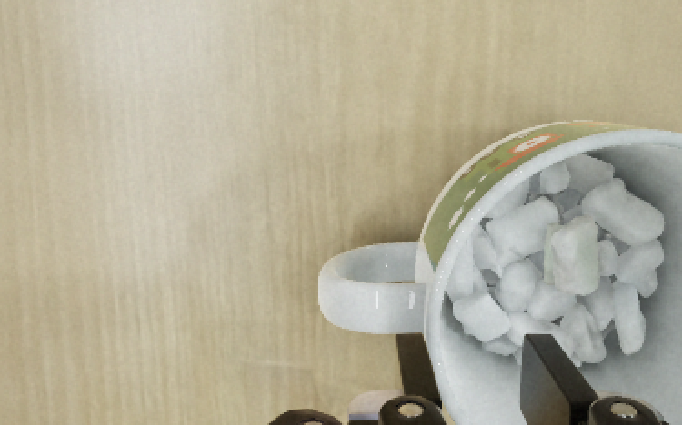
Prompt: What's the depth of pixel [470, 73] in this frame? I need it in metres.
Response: It's about 0.269m away.

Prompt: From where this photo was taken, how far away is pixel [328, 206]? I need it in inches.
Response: Looks like 11.1in.

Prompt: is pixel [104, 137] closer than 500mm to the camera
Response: yes

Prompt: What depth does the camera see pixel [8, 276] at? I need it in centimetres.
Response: It's 29.1cm away.

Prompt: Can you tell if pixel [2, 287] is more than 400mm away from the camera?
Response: no

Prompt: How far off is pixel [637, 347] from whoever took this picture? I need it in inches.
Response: Its depth is about 10.1in.

